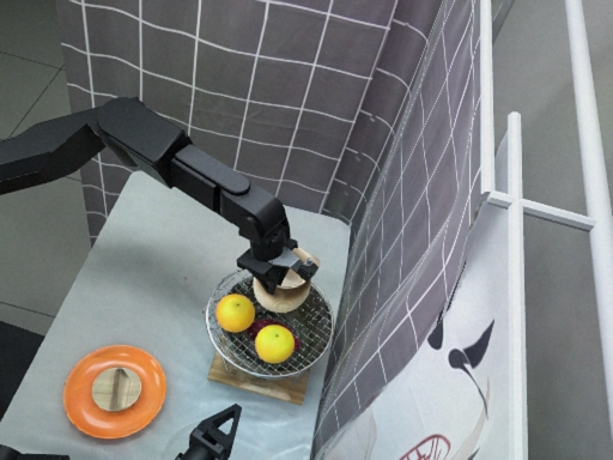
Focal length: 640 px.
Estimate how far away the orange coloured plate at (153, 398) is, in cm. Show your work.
Real span ≈ 19.9 cm
Edge pixels: (78, 428), (151, 355)
Span in pixels = √((151 − 78)² + (428 − 355)²) = 103 px
Distance = focal length × real span / span in pixels = 640 × 19.9 / 103 = 123.7 cm
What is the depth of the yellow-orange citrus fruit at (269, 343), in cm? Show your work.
Real span ≈ 7.3 cm
Edge pixels: (255, 343), (294, 343)
Span in pixels = 294 − 255 = 39 px
Distance = focal length × real span / span in pixels = 640 × 7.3 / 39 = 119.8 cm
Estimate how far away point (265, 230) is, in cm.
105.7
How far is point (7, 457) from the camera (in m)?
1.065
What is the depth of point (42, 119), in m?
2.719
